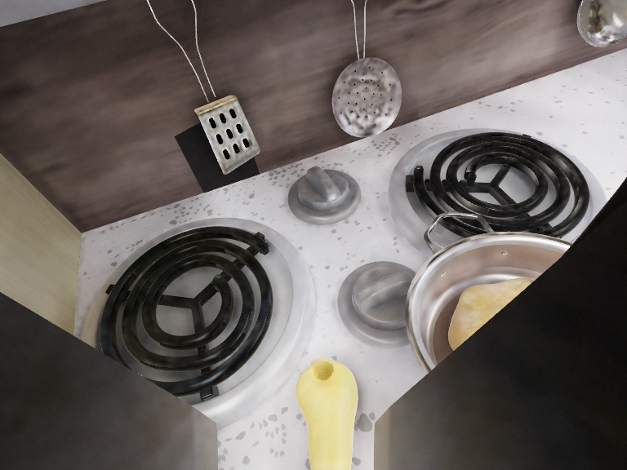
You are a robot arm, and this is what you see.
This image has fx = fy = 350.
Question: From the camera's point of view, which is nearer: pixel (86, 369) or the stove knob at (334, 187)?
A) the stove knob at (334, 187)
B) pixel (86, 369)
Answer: B)

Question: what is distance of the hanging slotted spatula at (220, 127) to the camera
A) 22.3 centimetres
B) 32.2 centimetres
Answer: A)

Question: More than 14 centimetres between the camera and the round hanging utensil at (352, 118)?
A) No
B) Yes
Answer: B)

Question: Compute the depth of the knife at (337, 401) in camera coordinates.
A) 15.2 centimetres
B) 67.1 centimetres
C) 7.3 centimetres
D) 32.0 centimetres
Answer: A)

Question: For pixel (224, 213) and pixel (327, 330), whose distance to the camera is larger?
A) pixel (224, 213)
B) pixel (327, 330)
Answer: A)

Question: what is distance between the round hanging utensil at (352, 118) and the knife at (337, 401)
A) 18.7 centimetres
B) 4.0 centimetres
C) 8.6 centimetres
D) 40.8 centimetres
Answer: A)

